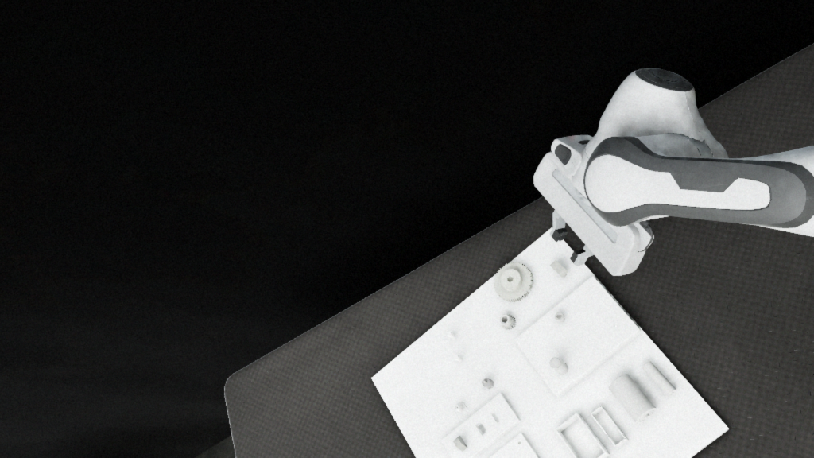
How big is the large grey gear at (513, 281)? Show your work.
Actual span ~ 6.2 cm
Opposite edges: (496, 291), (531, 273)
Apparent span = sqrt((531 - 496)**2 + (291 - 273)**2) = 39 px
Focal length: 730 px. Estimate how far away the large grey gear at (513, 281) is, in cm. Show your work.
Depth = focal length * actual span / apparent span = 730 * 6.2 / 39 = 116.1 cm
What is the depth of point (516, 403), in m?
1.075
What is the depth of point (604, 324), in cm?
104.3
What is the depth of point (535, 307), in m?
1.117
